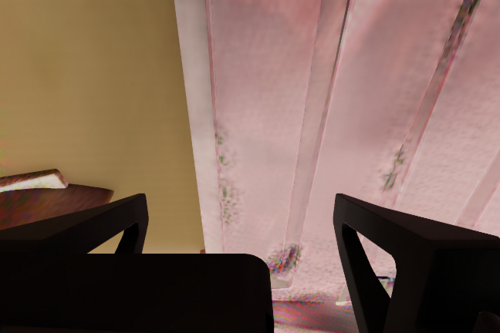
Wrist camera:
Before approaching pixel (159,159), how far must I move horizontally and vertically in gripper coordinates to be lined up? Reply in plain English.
The sideways and vertical offset from the gripper's axis to pixel (159,159) is 5.2 cm to the left and 1.0 cm down.
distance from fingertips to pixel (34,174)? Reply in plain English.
Pixel (34,174) is located 15.2 cm from the end effector's fingertips.
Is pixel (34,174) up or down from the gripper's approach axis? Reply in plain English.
To aim directly at pixel (34,174), the end effector must shift, in its own frame, down.
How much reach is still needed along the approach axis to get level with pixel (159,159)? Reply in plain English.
Projected onto the approach axis, the distance from the fingertips to pixel (159,159) comes to 7.3 cm.
